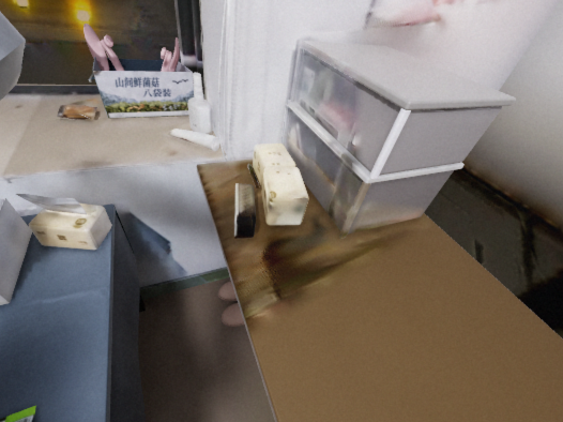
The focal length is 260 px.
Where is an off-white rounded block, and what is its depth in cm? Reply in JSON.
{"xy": [277, 191], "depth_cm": 60.4}
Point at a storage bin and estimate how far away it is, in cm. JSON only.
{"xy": [412, 101], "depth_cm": 41.8}
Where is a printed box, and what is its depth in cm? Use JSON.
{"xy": [125, 87], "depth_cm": 87.6}
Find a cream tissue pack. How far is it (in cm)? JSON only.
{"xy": [51, 226], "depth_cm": 61.4}
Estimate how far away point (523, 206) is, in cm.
112.4
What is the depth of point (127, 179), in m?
0.774
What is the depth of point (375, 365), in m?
0.447
